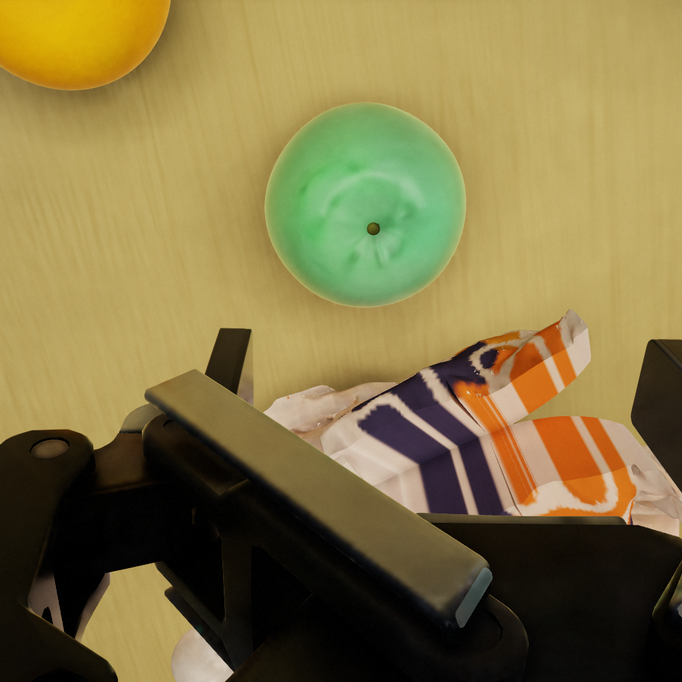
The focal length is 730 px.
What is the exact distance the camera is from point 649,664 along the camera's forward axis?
0.257 feet

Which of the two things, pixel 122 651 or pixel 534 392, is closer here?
pixel 534 392

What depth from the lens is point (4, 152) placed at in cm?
31.5

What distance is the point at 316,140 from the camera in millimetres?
262

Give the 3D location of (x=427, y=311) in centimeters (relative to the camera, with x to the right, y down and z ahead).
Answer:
(4.1, -1.4, 34.9)

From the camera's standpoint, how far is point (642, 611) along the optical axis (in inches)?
3.36

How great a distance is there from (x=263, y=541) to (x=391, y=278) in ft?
0.601

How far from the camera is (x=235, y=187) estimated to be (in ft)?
1.060

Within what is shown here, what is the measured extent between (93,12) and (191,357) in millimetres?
164

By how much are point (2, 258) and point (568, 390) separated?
278mm

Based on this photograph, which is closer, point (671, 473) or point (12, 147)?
point (671, 473)

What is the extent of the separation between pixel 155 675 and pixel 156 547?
0.378 meters

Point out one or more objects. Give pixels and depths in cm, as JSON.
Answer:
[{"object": "green toy apple", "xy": [369, 194], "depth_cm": 25.2}]

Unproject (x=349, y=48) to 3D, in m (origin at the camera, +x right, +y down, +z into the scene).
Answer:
(0.004, -0.120, 0.301)

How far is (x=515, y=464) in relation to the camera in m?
0.283

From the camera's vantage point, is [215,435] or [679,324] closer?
[215,435]

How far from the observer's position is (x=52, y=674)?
73 millimetres

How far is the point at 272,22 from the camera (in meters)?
0.296
